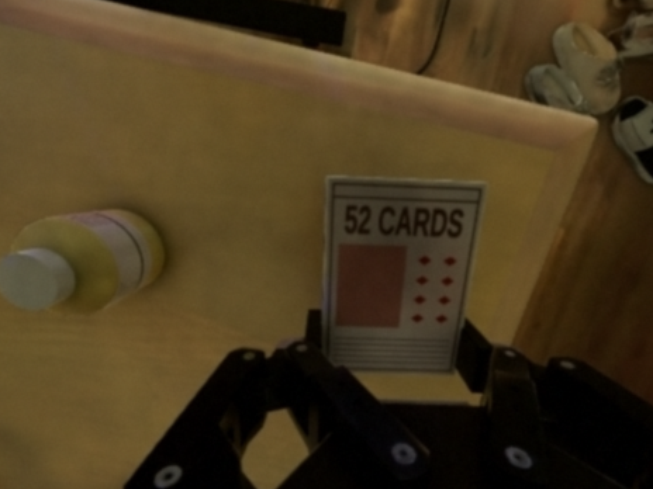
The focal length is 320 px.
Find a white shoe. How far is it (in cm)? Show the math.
Pixel: (579, 56)
Endpoints: (565, 24), (617, 101)
Apparent size = √((617 − 565)² + (101 − 24)²) = 93 px
Physical size ≈ 24.4 cm
Depth = focal length × physical size ÷ apparent size = 320 × 24.4 ÷ 93 = 84.0 cm
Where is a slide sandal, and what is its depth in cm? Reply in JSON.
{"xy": [645, 125], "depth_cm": 84.6}
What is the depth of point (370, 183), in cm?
12.6
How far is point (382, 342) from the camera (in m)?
0.15
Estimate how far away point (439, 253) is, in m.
0.14
